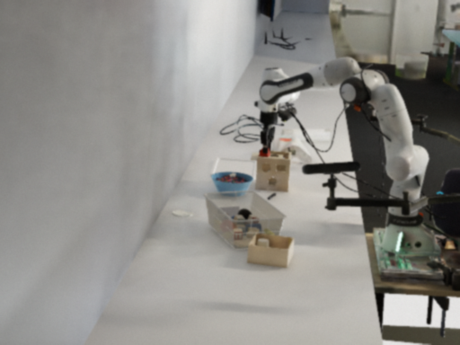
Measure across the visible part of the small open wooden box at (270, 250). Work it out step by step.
Physical size ≈ 15.5 cm
Opposite edges: (247, 247), (292, 253)
Size in the image = sqrt((292 - 247)^2 + (253 - 247)^2) = 45 px
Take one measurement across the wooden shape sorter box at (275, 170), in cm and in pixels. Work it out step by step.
Physical size ≈ 14.2 cm
Opposite edges: (256, 169), (290, 172)
Size in the image = sqrt((290 - 256)^2 + (172 - 169)^2) = 34 px
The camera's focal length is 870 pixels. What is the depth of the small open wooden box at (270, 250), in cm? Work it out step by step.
Depth = focal length * physical size / size in the image = 870 * 15.5 / 45 = 299.7 cm
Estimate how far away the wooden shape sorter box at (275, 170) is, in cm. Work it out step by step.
Depth = focal length * physical size / size in the image = 870 * 14.2 / 34 = 363.4 cm
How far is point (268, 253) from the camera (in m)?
2.816
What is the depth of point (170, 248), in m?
2.935
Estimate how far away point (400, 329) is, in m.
4.939
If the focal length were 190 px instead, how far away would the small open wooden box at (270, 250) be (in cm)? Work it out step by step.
Depth = focal length * physical size / size in the image = 190 * 15.5 / 45 = 65.4 cm
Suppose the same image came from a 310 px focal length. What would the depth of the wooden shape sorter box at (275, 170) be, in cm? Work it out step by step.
Depth = focal length * physical size / size in the image = 310 * 14.2 / 34 = 129.5 cm
